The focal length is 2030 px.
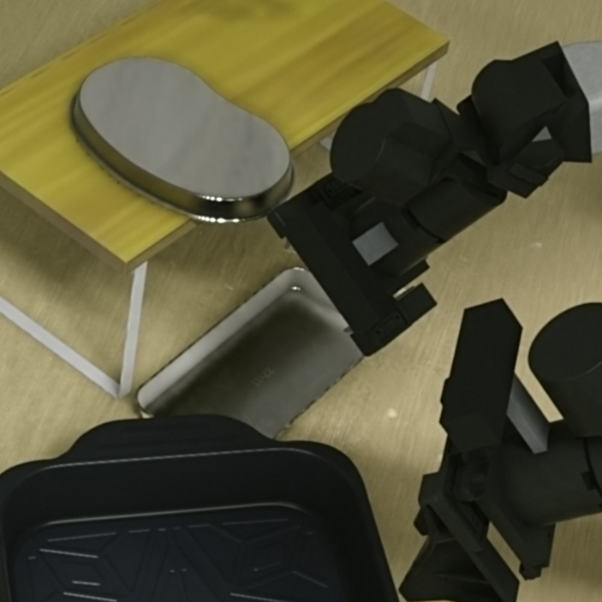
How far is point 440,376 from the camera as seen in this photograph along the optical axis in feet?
5.513

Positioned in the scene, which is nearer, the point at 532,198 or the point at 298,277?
the point at 298,277

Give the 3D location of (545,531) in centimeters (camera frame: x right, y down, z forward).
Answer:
(14.2, 13.4, 118.7)

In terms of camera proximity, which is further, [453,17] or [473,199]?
[453,17]

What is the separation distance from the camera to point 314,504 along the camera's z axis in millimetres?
1551

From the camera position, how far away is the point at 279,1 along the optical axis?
5.681ft

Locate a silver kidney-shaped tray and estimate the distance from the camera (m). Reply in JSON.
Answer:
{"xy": [156, 110], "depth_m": 1.576}

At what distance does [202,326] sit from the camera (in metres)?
1.681

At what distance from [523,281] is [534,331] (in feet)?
0.198

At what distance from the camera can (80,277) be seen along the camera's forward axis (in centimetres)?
170.1

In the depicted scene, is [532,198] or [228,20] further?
[532,198]

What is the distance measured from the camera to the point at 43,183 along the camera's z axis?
5.025 ft

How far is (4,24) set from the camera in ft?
6.296

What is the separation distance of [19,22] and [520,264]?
0.535 m

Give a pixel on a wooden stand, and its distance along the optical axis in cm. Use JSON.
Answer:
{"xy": [342, 32], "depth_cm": 171.3}

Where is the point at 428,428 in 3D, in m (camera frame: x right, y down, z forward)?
(0.103, 0.103, 1.638)

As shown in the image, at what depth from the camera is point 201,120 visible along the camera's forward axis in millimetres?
1576

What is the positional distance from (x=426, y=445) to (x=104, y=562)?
28.6cm

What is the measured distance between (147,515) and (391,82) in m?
0.419
